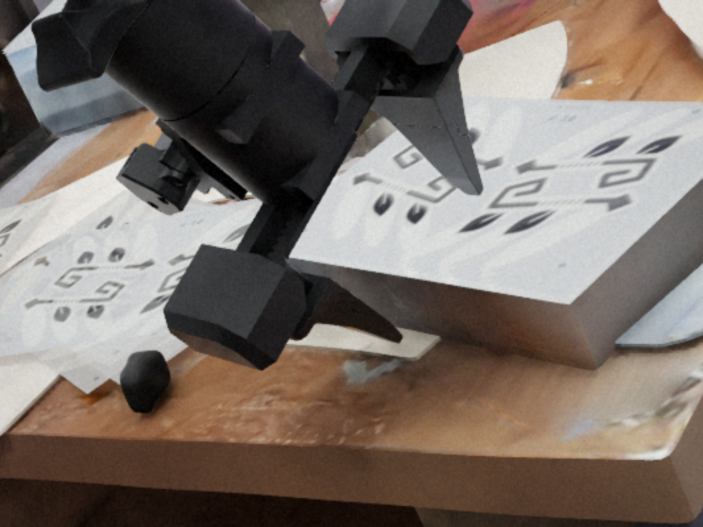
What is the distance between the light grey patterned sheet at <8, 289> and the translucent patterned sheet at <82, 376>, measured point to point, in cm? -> Approximately 17 cm.
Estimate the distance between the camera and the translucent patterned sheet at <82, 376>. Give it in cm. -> Approximately 82 cm.
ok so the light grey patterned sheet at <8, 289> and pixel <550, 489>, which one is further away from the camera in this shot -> The light grey patterned sheet at <8, 289>.
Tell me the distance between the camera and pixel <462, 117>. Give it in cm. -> Approximately 68 cm.
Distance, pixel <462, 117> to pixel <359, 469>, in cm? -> Approximately 16 cm.
